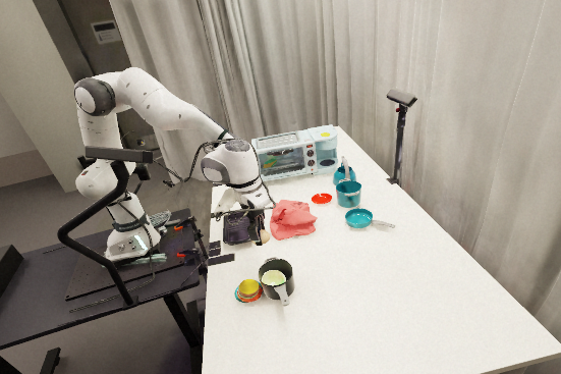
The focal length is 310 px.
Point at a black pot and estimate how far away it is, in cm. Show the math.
Location: (274, 262)
Edge pixels: (272, 256), (280, 299)
Span in pixels = √((280 − 272)² + (299 − 256)²) = 44 px
Actual span ≈ 14.9 cm
Depth = focal length × actual span / span in pixels = 310 × 14.9 / 44 = 105.0 cm
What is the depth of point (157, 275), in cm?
123.1
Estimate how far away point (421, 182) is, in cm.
149.5
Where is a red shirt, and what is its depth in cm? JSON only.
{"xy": [286, 216], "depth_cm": 127.1}
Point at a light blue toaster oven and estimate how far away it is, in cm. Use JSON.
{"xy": [304, 156], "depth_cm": 158.1}
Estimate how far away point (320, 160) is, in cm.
172.0
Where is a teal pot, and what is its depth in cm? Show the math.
Location: (344, 198)
Edge pixels: (335, 193), (361, 193)
Span in pixels = 361 − 335 = 26 px
Actual span ≈ 11.0 cm
Depth = focal length × actual span / span in pixels = 310 × 11.0 / 26 = 131.2 cm
